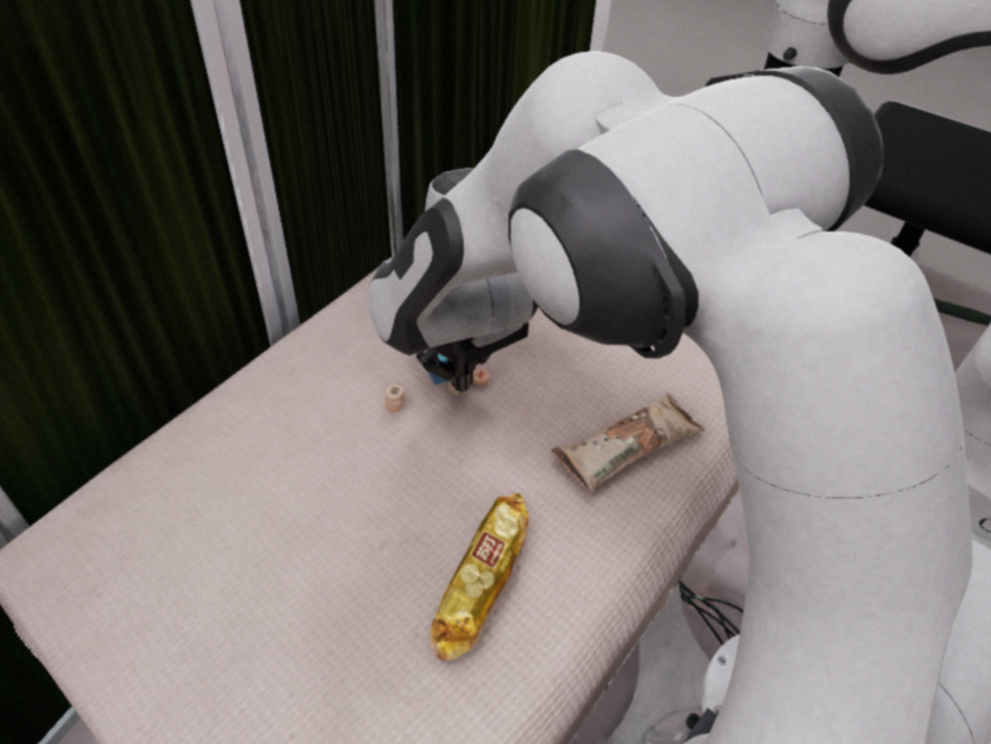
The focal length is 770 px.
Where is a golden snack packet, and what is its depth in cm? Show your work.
Pixel: (461, 622)
Opposite edges: (439, 658), (523, 498)
Size in the image = √((523 - 439)² + (658 - 498)²) = 181 px
Real size ≈ 20.2 cm
Distance from the camera = focal length · real size / size in the image = 770 · 20.2 / 181 = 85.9 cm
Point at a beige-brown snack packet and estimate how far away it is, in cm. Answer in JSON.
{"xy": [641, 428], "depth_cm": 100.4}
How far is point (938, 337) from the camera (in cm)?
35.2
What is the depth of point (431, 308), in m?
0.71
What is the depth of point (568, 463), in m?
0.98
